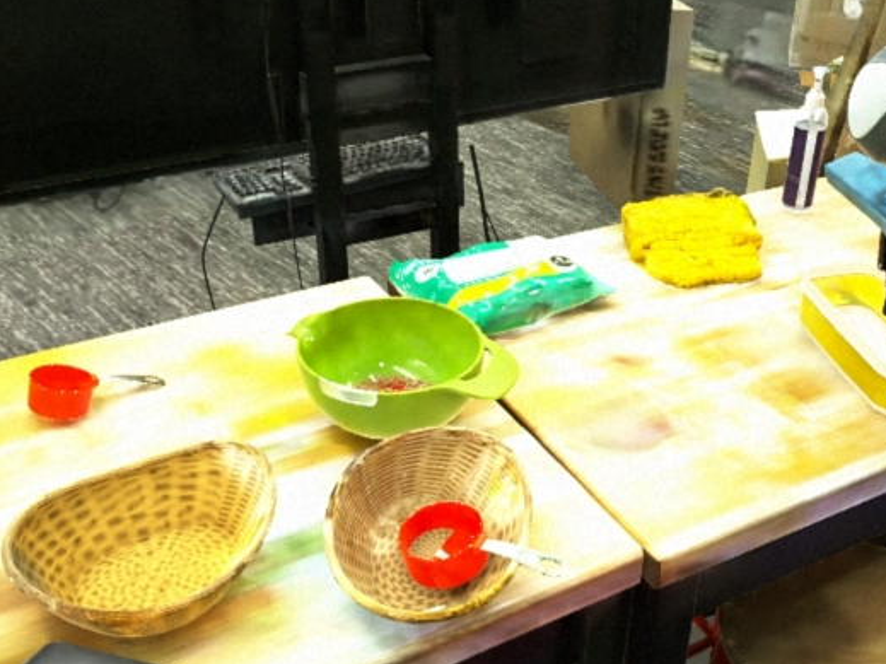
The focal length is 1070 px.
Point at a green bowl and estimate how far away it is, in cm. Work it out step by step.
Pixel: (425, 338)
Opposite edges: (307, 391), (484, 335)
Size in the image = sqrt((484 - 307)^2 + (391 - 335)^2) = 186 px
Real size ≈ 18.9 cm
Depth = focal length * real size / size in the image = 1070 * 18.9 / 186 = 108.7 cm
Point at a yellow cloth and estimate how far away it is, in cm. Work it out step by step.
Pixel: (711, 255)
Opposite edges: (624, 244), (761, 233)
Size in the image = sqrt((761 - 624)^2 + (244 - 233)^2) = 137 px
Real size ≈ 18.3 cm
Depth = focal length * real size / size in the image = 1070 * 18.3 / 137 = 142.9 cm
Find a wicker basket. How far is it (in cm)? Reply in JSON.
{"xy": [120, 536], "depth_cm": 93.4}
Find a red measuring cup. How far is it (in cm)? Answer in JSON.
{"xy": [64, 383], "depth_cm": 111.6}
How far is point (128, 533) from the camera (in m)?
0.939
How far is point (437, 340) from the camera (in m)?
1.164
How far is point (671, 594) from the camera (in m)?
1.017
